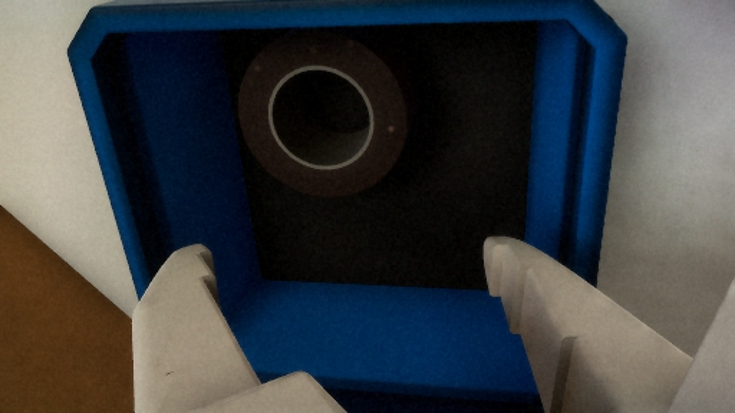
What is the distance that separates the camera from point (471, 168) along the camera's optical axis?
17.8 cm

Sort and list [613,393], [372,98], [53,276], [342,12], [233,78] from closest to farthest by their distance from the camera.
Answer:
[613,393]
[342,12]
[372,98]
[233,78]
[53,276]

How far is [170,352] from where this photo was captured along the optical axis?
0.080 meters

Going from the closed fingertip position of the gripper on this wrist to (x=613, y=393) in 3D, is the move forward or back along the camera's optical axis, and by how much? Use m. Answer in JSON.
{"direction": "back", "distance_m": 0.050}

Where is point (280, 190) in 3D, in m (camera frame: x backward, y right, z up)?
(-0.193, -0.028, 0.005)

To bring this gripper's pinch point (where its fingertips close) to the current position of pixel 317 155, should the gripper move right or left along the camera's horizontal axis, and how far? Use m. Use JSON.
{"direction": "left", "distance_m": 0.021}

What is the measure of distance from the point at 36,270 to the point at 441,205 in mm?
149

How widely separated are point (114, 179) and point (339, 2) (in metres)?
0.069

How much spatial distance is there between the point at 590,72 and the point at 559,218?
3.9 centimetres

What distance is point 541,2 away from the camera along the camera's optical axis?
0.106 metres

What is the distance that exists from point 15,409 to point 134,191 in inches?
3.80

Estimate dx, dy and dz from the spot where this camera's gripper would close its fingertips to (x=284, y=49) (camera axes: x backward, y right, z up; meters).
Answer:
(-0.024, -0.028, 0.046)

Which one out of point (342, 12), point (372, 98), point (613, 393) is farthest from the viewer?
point (372, 98)

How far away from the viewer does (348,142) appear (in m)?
0.172

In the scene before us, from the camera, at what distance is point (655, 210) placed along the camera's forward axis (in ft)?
0.580

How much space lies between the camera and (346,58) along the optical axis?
0.144 metres

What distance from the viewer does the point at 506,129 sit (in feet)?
0.560

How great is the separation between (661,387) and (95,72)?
0.121m

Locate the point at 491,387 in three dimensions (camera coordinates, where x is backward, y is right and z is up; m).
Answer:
(-0.163, 0.034, -0.050)

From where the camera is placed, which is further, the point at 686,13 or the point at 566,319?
the point at 686,13

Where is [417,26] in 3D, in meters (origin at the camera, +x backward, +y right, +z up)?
(-0.162, 0.013, 0.049)

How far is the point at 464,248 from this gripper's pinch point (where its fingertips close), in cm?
7.4

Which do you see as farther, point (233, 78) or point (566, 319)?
point (233, 78)

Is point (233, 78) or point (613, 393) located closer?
point (613, 393)

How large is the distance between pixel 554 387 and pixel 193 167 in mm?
116

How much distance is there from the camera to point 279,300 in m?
0.201

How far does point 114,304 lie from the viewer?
0.233 metres
